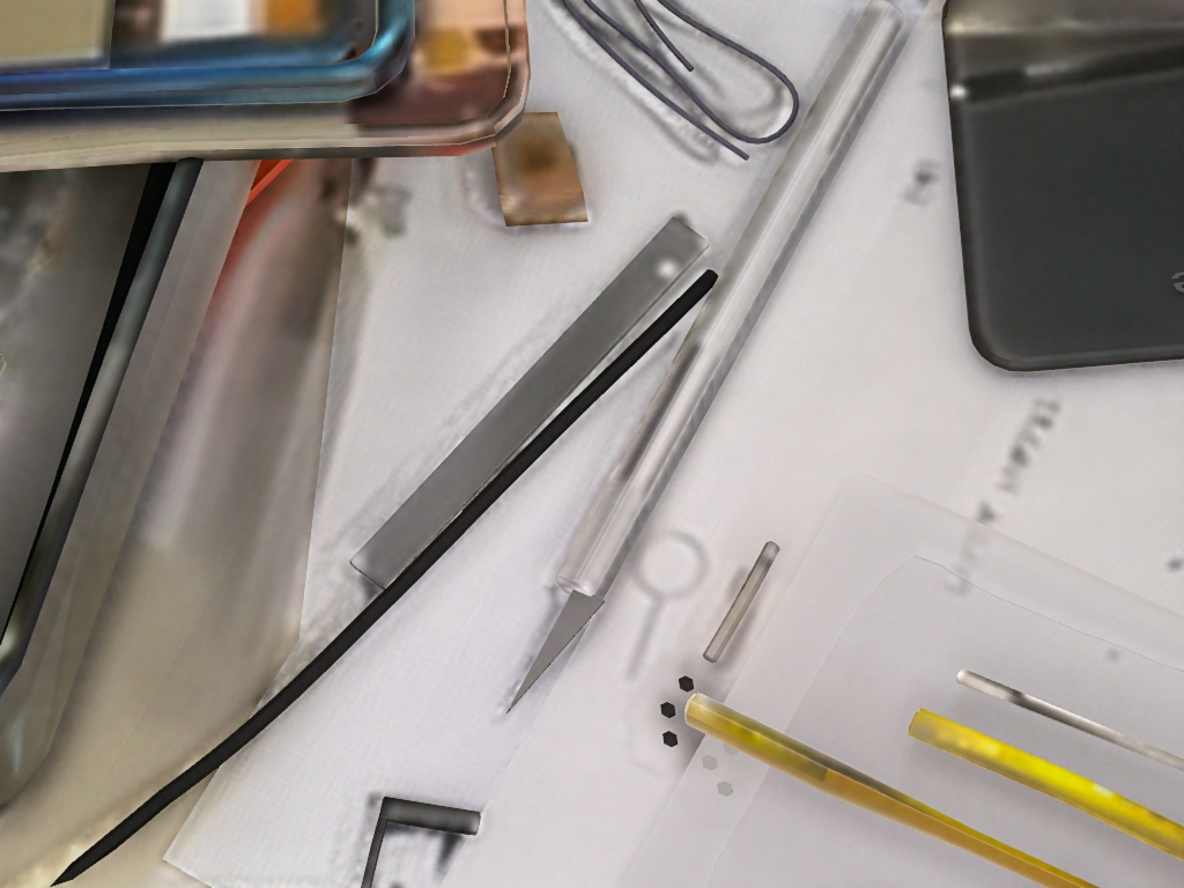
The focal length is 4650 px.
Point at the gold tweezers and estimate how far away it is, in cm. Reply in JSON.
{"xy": [749, 739], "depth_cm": 71.8}
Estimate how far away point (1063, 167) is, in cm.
78.1
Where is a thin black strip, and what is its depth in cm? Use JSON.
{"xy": [82, 864], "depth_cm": 74.2}
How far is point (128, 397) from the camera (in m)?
0.723
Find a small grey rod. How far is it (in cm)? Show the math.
Location: (726, 633)
Edges: (708, 661), (775, 543)
Size in pixels = √((775 - 708)² + (661 - 543)²) = 136 px
Real size ≈ 2.3 cm
Depth = focal length × real size / size in pixels = 4650 × 2.3 / 136 = 78.6 cm
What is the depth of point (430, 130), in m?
0.721
